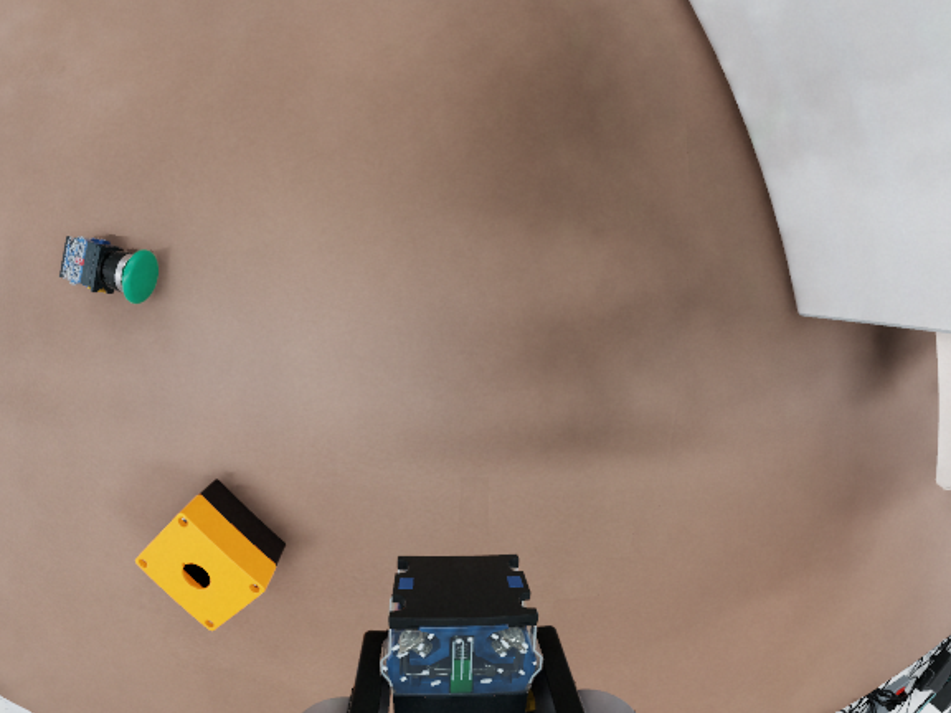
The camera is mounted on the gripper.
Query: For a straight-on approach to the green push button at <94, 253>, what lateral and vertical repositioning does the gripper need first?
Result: 0.253 m left and 0.123 m up
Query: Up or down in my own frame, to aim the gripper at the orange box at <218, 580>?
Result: Down
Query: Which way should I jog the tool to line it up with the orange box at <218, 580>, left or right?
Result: Left
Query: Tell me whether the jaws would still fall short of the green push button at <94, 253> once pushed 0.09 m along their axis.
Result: Yep
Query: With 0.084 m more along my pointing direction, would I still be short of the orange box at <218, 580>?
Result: Yep
